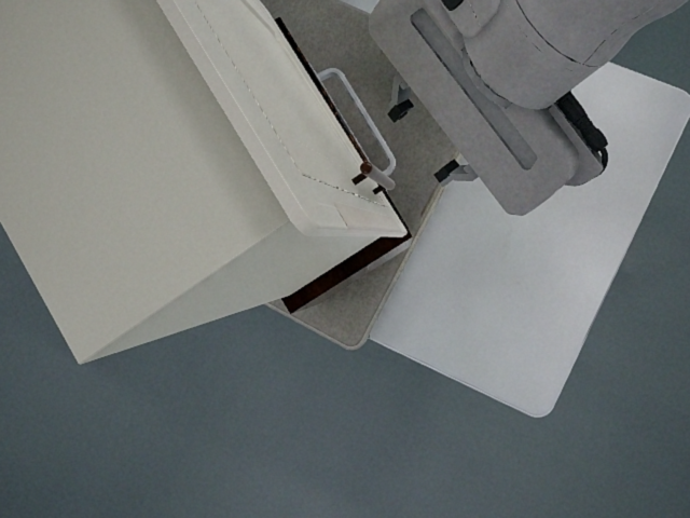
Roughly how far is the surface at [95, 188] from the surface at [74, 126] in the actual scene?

~3.6 cm

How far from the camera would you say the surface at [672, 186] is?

~163.3 cm

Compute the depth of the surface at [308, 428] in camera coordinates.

~173.7 cm

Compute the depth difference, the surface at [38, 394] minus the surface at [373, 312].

~102.0 cm

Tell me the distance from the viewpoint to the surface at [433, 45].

~37.7 cm

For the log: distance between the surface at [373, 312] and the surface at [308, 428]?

~104.5 cm

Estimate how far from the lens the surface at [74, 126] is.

~28.0 cm

